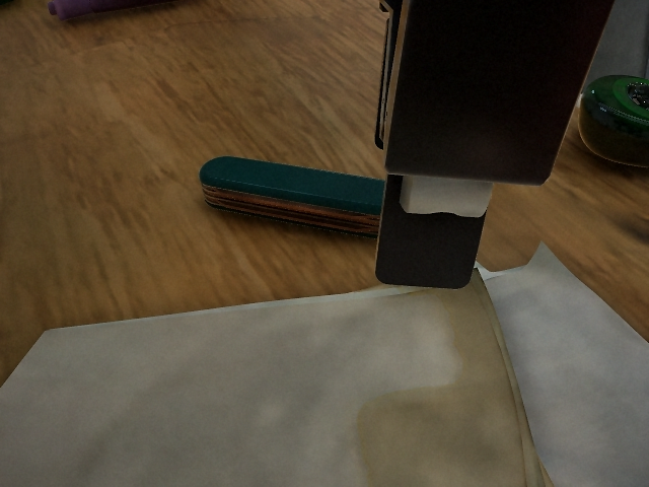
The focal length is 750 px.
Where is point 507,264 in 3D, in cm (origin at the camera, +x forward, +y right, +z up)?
(26.0, 6.4, -0.7)

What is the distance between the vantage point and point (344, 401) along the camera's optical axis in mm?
206

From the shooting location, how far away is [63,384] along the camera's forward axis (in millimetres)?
227

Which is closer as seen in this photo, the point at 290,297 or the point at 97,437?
the point at 97,437

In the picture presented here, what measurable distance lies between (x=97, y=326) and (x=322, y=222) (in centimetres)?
8.9

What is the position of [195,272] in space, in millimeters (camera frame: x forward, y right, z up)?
(277, -48, -11)

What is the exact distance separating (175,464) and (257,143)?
0.600ft

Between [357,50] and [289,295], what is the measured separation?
0.666 feet

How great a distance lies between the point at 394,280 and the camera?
0.558 ft

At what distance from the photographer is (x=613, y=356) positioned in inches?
8.33

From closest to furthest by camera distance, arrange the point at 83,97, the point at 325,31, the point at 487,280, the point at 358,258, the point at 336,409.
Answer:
the point at 336,409 → the point at 487,280 → the point at 358,258 → the point at 83,97 → the point at 325,31

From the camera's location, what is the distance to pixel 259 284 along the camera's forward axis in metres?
0.267

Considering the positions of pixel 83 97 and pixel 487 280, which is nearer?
pixel 487 280

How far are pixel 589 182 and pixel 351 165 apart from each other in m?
0.098

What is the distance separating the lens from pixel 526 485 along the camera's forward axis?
0.179 m

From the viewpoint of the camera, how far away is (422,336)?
0.734 ft

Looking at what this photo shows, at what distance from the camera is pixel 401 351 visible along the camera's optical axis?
220 mm

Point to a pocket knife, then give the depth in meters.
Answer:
(316, 209), 0.279 meters
